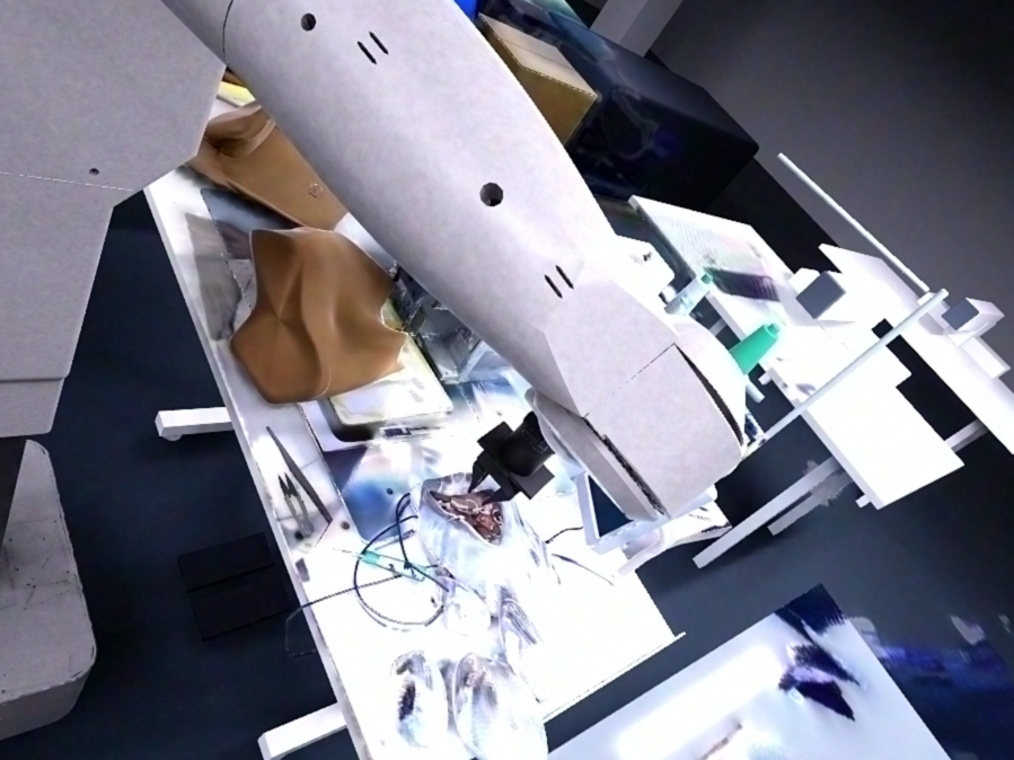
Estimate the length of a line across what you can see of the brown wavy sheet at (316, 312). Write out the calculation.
Actual span ≈ 24.5 cm
Endpoints: (312, 227), (321, 399)
Apparent span = √((321 − 312)² + (399 − 227)²) = 172 px
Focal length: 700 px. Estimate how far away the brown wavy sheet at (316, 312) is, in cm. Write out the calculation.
Distance = focal length × actual span / apparent span = 700 × 24.5 / 172 = 99.7 cm
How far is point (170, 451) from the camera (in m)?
1.793
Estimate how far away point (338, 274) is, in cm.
104.7
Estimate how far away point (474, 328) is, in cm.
36.2
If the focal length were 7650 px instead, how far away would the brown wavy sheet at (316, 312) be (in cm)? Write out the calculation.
Distance = focal length × actual span / apparent span = 7650 × 24.5 / 172 = 1089.7 cm
